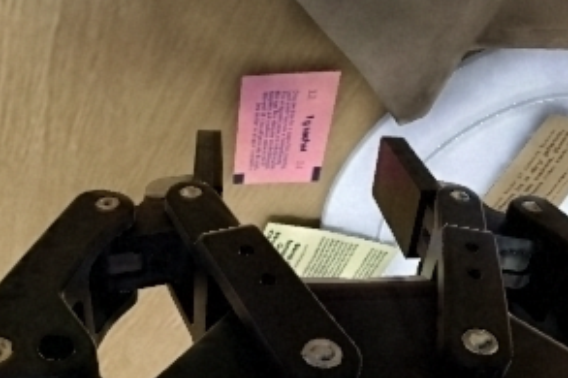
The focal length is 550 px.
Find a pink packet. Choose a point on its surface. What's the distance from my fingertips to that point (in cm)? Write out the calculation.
Where the fingertips would meet: pixel (298, 158), depth ≈ 17.3 cm
Pink packet: pixel (282, 140), depth ≈ 20.0 cm
Ahead = object depth - fingertip depth = 20.0 - 17.3 = 2.7 cm
Right of the fingertips ≈ -0.2 cm
Down from the fingertips ≈ -0.5 cm
Total distance = √(ahead² + right² + down²) = √(2.7² + (-0.2)² + (-0.5)²) = 2.8 cm
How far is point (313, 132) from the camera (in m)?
0.198
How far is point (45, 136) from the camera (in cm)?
20.4
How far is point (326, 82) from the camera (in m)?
0.183
